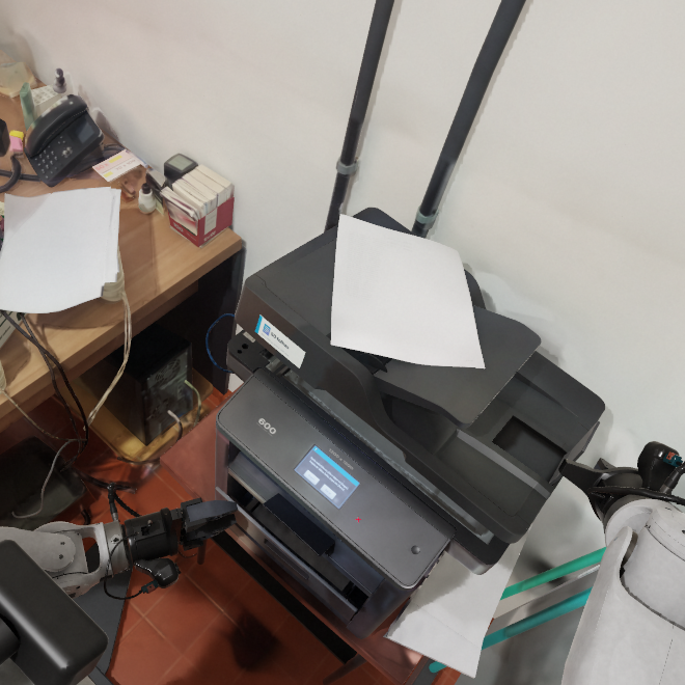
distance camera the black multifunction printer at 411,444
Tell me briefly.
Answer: Somewhere near 0.83 metres.
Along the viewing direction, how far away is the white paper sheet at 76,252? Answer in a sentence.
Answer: It's 1.25 metres away.
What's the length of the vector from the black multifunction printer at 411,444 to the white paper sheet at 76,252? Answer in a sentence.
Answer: It comes to 0.80 metres.
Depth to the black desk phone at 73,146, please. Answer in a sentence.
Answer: It's about 1.54 metres away.
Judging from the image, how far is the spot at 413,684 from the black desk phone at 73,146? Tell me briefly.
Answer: Close to 1.63 metres.
